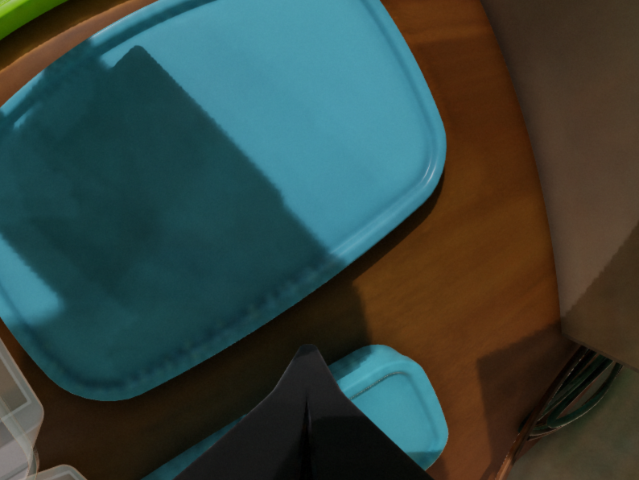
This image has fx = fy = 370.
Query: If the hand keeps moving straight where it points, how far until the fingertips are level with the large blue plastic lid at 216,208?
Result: 2.9 centimeters.
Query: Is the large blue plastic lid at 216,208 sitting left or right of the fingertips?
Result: Left.
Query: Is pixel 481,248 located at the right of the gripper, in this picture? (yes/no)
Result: Yes.
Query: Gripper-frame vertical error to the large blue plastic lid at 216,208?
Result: Up 4.0 centimeters.
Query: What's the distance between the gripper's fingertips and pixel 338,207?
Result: 5.6 centimeters.
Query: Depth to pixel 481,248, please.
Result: 17.1 centimeters.
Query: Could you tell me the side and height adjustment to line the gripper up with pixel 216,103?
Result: Left 3.1 centimeters and up 7.5 centimeters.
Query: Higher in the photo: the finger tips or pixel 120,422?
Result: The finger tips.
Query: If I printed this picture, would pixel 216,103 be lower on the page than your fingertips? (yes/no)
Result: No.
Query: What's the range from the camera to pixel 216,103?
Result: 11.3 centimeters.
